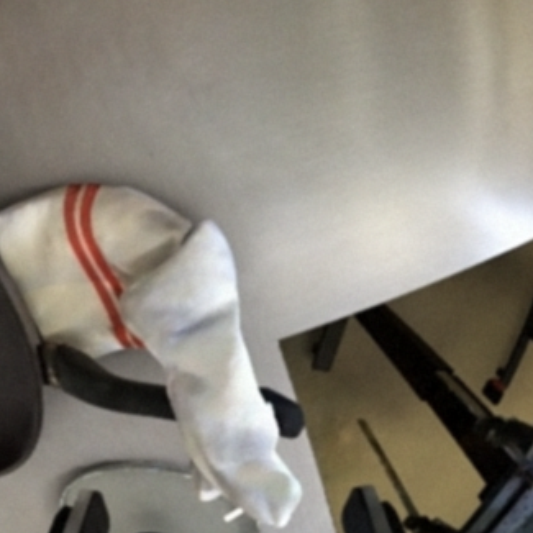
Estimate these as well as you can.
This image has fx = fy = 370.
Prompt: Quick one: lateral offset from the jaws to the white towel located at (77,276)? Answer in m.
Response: I'd say 0.10 metres left.

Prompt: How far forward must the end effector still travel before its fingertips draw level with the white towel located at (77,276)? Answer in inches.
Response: 6 inches from the fingertips.

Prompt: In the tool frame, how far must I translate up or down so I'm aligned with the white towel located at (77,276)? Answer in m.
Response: It's 0.03 metres up.

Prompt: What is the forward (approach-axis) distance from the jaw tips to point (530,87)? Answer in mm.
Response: Looks like 182 millimetres.

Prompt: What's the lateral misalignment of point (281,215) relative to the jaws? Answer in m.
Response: About 0.05 metres right, I think.

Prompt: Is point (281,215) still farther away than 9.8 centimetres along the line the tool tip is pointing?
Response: yes

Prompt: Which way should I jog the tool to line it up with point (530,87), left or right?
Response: Looks like right.

